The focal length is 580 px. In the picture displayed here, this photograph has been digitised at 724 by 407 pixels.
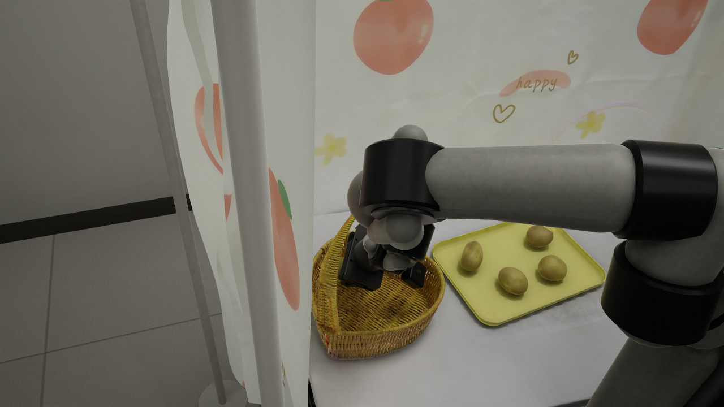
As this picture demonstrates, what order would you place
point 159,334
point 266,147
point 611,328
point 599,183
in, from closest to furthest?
point 266,147 → point 599,183 → point 611,328 → point 159,334

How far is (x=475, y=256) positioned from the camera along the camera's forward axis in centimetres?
111.4

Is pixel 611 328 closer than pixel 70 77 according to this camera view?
Yes

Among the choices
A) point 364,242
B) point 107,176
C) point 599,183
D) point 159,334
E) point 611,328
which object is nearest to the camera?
point 599,183

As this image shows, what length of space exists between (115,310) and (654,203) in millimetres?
1832

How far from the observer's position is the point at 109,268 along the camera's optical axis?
80.68 inches

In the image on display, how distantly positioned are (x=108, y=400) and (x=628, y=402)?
4.851 ft

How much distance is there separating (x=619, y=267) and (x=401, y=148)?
23.0 cm

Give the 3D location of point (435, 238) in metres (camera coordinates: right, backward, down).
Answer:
(0.155, -1.210, 0.073)

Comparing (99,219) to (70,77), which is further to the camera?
(99,219)

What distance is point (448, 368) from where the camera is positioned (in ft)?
3.221

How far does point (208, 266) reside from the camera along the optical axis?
208.0 cm

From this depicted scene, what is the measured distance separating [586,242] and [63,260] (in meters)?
1.764

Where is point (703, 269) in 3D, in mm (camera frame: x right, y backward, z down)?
(292, -492, 57)

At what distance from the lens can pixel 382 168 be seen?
526mm

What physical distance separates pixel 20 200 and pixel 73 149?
287 mm

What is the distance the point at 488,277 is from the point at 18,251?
5.802ft

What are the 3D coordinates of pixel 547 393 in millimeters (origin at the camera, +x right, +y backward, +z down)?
(308, -956, 316)

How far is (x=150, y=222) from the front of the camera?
222.8 cm

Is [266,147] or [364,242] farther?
[364,242]

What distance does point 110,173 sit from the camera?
2.071 metres

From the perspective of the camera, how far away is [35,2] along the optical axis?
1627mm

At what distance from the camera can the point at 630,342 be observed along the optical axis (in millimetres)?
701
